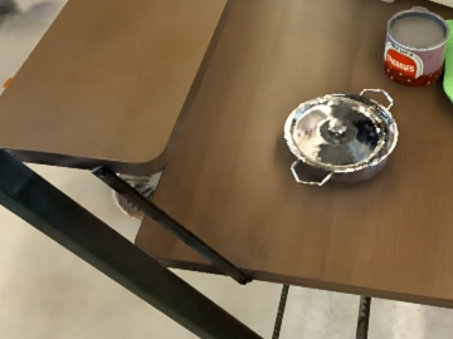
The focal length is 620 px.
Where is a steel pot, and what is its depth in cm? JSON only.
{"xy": [381, 112], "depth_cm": 60.9}
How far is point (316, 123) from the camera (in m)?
0.59
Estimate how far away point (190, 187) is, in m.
0.58
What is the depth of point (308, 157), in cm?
56.1
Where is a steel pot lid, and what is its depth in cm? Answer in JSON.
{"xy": [349, 132], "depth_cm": 58.4}
